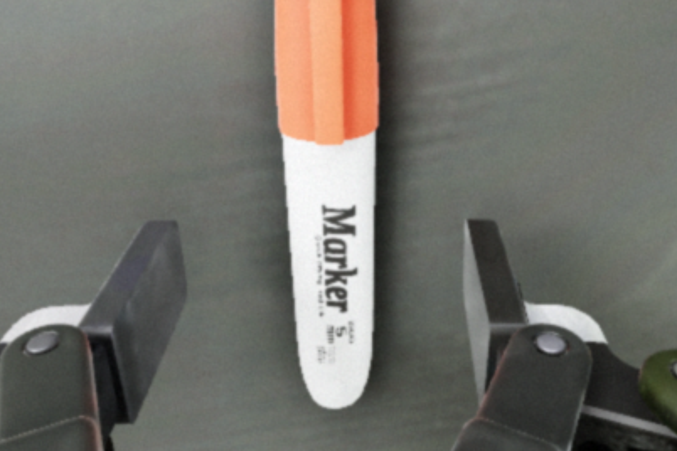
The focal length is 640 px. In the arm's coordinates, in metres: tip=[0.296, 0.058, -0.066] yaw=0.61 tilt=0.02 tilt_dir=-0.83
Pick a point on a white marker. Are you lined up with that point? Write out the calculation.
White marker: at (319, 239)
Where the gripper would land: (327, 229)
Offset right in the image ~ -0.002 m
Offset up in the image ~ -0.003 m
Image right, in the arm's axes = (cos(yaw), sin(yaw)) = (cos(0.61), sin(0.61)) = (0.820, 0.573)
Image up, in the arm's axes = (-sin(yaw), cos(yaw)) = (-0.573, 0.820)
Move = offset right * image right + offset up * image up = -0.002 * (0.820, 0.573) + (-0.003) * (-0.573, 0.820) = (0.000, -0.004) m
New position = tip + move = (0.296, 0.058) + (0.000, -0.004) = (0.296, 0.054) m
Distance to move = sqrt(0.000**2 + (-0.004)**2) = 0.004 m
Lined up (within 0.02 m)? 0.004 < 0.02, so yes
